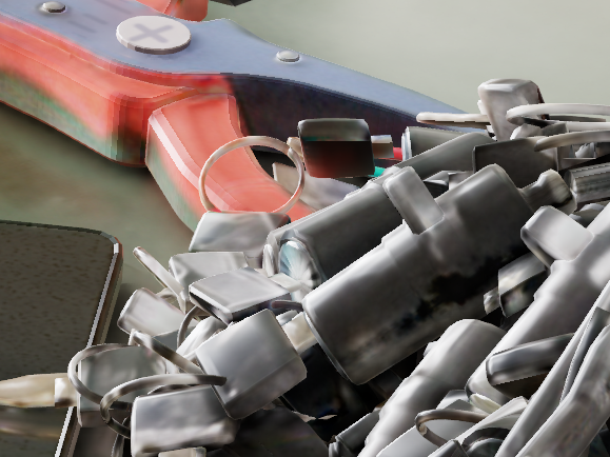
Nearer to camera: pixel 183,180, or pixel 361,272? Pixel 361,272
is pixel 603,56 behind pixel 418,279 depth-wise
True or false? True
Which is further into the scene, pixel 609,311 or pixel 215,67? Pixel 215,67
